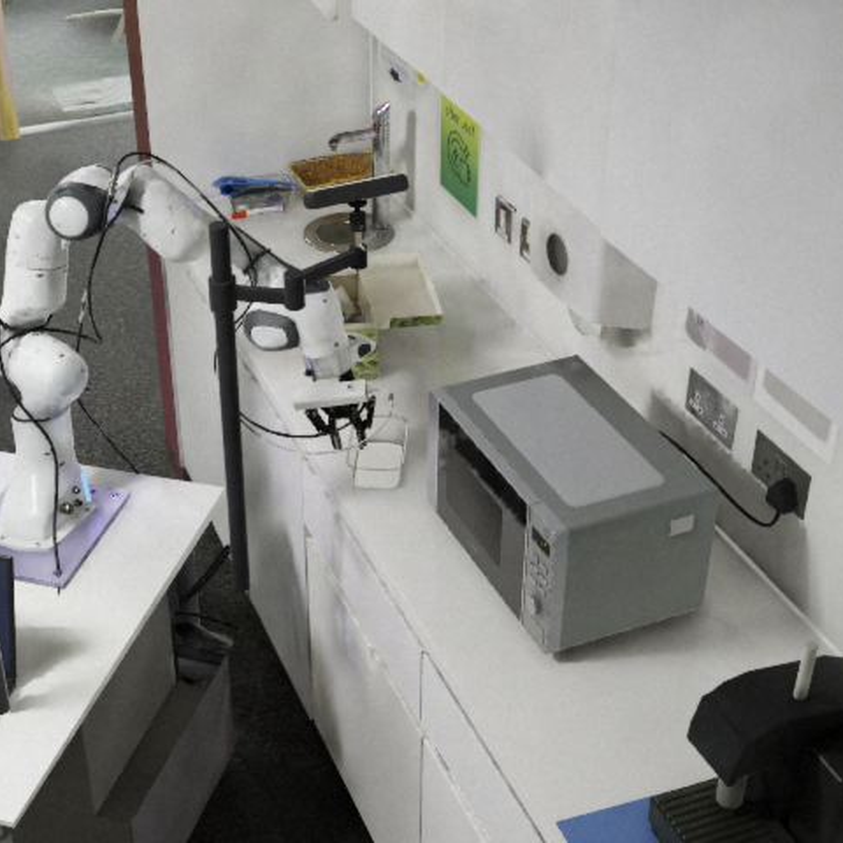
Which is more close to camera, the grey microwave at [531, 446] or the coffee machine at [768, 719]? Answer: the coffee machine
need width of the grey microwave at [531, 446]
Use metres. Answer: approximately 0.50m
